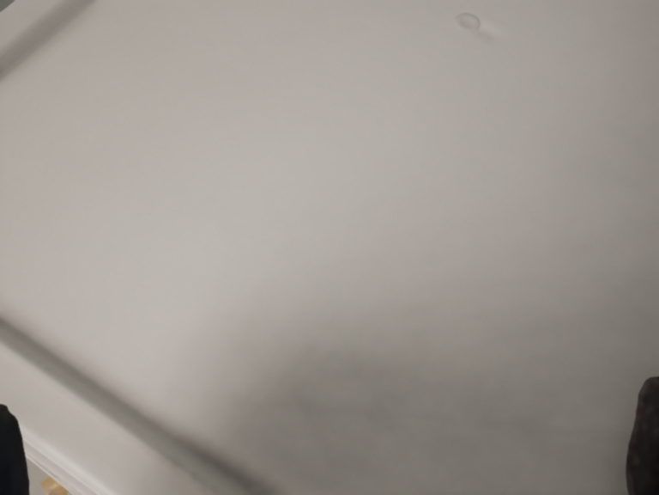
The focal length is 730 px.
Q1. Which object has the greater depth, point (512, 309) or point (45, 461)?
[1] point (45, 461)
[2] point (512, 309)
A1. [1]

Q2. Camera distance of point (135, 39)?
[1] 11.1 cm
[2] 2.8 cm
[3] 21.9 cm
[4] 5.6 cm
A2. [3]

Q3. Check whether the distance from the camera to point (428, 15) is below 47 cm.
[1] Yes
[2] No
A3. [1]

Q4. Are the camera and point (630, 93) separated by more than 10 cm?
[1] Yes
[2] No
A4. [1]

